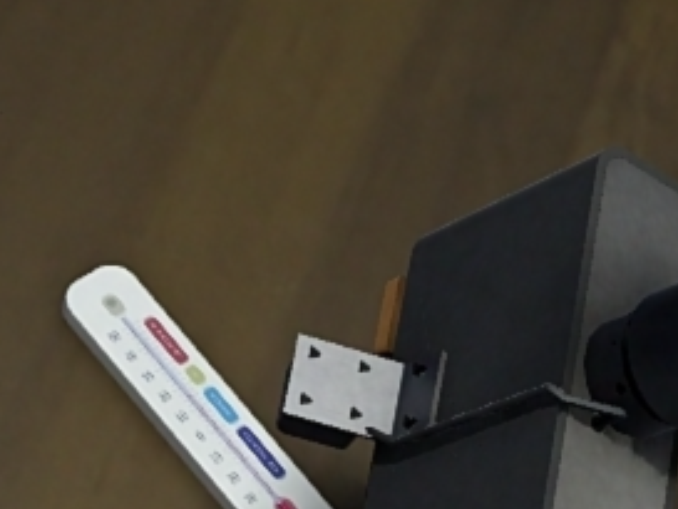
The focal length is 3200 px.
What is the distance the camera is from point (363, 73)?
4.227 ft

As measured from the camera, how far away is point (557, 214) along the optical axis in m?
0.957

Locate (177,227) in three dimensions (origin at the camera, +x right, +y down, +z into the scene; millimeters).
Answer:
(-62, -10, 1223)

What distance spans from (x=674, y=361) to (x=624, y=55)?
1.489 ft

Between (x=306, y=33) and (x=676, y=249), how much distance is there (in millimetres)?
357

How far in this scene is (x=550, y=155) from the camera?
1293 millimetres

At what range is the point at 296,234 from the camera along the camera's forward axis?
1237mm

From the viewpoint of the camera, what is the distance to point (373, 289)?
48.55 inches

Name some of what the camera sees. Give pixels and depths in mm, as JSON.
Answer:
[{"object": "white thermometer", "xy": [115, 304], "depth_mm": 1186}]

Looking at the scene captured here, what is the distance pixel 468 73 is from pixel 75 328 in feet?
0.715

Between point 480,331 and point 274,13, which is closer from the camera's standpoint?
point 480,331

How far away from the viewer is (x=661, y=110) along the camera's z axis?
4.339 ft

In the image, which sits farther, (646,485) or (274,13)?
(274,13)

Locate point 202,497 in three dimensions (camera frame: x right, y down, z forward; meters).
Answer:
(-0.050, 0.088, 1.162)

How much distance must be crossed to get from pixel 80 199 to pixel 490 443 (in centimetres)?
32.7

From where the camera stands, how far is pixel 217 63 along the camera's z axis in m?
1.270

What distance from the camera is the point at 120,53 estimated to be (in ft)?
4.131
